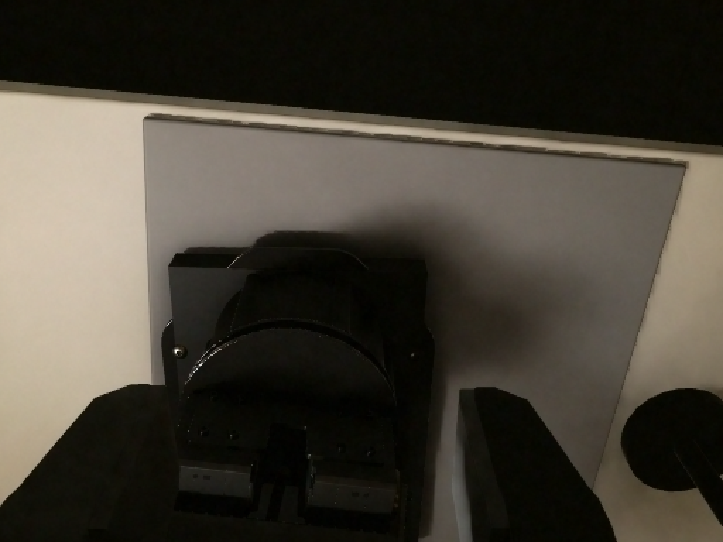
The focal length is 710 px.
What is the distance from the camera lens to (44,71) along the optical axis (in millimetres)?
767

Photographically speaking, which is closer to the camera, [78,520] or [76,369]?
[78,520]

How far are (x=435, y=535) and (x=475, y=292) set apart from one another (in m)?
0.180

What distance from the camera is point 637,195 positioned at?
0.371m

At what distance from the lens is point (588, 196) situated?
371mm

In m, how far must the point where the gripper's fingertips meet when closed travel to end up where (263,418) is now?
0.174

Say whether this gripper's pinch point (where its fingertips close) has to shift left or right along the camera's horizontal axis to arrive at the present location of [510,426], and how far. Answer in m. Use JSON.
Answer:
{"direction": "right", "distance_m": 0.033}

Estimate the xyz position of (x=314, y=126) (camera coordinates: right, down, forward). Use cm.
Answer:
(-2.4, -7.4, 36.1)

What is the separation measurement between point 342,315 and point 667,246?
0.191m

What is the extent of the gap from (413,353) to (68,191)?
20.4 cm

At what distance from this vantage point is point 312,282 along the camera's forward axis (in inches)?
14.06

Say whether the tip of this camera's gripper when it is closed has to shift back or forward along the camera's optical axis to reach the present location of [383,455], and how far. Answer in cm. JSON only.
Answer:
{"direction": "forward", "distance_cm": 15.8}

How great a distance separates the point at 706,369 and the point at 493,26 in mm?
464

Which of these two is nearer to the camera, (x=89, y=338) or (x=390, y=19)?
(x=89, y=338)

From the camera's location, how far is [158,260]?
0.384 metres

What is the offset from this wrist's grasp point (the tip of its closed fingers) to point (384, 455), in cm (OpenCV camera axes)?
(1.8, 4.7, 16.2)

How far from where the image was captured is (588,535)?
93 millimetres

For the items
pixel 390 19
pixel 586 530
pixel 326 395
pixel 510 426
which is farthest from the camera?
pixel 390 19

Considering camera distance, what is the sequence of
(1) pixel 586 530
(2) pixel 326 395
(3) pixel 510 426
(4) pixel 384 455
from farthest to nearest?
(2) pixel 326 395, (4) pixel 384 455, (3) pixel 510 426, (1) pixel 586 530

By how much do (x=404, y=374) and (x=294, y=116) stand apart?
0.153 m

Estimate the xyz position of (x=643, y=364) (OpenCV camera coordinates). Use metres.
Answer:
(0.168, 0.056, 0.422)

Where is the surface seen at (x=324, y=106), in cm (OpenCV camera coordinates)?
(-4.2, -18.3, 78.6)

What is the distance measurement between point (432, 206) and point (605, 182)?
0.090 m

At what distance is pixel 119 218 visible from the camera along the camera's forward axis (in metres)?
0.380

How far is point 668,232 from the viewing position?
387 millimetres

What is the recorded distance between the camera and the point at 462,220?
0.376 meters

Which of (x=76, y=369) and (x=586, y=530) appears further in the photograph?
(x=76, y=369)
